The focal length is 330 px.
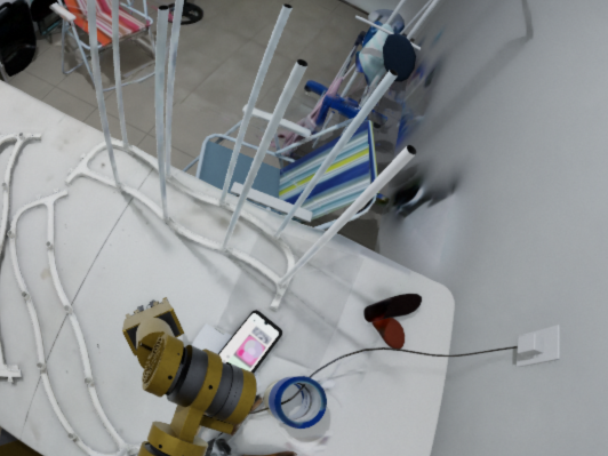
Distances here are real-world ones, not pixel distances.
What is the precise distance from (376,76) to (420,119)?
1.01 m

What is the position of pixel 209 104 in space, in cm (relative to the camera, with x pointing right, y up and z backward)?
(-57.0, 73.0, -183.5)

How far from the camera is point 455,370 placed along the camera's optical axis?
2.660ft

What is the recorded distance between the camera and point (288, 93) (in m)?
0.33

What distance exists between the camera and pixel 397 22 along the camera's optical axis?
5.410 feet

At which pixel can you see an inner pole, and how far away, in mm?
(93, 23), 324 mm

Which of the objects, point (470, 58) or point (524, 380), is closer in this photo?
point (524, 380)

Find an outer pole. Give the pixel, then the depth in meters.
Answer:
[170, 65], 0.456 meters

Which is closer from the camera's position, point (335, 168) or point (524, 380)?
point (524, 380)

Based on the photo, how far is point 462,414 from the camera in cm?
70.0

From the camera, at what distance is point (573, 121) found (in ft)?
2.31

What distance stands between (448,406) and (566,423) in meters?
0.38

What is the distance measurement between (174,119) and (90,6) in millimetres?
1519

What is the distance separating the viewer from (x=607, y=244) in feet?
1.64

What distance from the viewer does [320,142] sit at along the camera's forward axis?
2000 mm

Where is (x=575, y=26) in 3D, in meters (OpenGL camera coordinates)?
(0.968, 0.738, -0.753)

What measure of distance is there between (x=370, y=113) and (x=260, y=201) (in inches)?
52.28

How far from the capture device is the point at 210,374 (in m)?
0.28

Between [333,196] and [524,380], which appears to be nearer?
[524,380]
